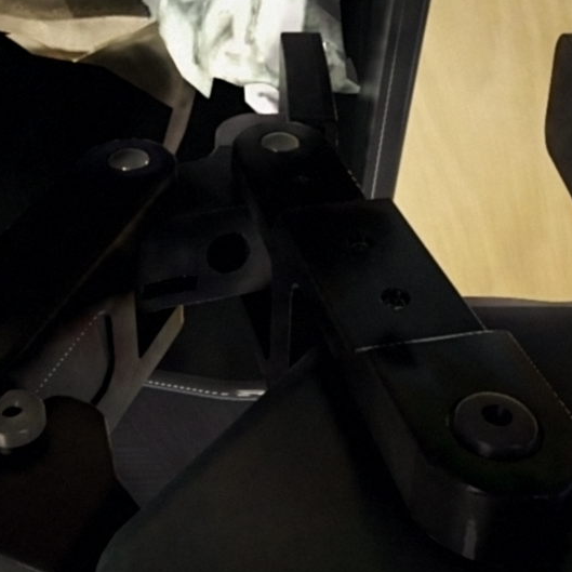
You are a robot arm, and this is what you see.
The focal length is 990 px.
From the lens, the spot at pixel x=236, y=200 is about 12.1 centimeters away.
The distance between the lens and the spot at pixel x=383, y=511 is 8.0 centimeters.
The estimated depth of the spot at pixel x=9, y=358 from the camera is 8.8 centimeters.
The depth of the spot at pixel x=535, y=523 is 7.3 centimeters.
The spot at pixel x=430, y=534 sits 7.6 centimeters from the camera.
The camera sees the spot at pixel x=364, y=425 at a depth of 8.7 centimeters.
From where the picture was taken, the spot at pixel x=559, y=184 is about 58.1 centimeters away.
